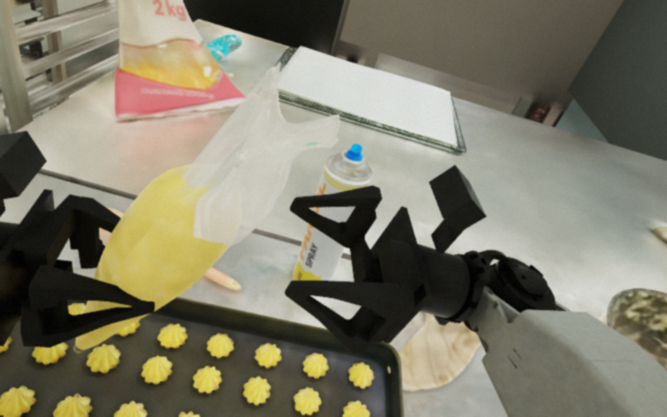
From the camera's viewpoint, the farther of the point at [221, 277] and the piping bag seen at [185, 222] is the point at [221, 277].
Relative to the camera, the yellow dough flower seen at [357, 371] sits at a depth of 23 inches.
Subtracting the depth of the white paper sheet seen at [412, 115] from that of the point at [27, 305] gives -39 inches.
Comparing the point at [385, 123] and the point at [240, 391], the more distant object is the point at [385, 123].
